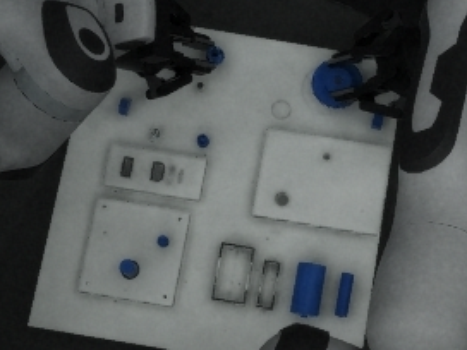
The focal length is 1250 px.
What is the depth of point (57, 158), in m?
1.490
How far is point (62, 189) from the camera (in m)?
1.473
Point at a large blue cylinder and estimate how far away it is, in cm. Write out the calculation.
Location: (308, 294)
Edge pixels: (303, 317), (312, 264)
Apparent size = √((312 − 303)² + (317 − 264)²) = 54 px
True size ≈ 6.1 cm
Distance = focal length × true size ÷ apparent size = 1250 × 6.1 ÷ 54 = 141.2 cm
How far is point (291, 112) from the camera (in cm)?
151.2
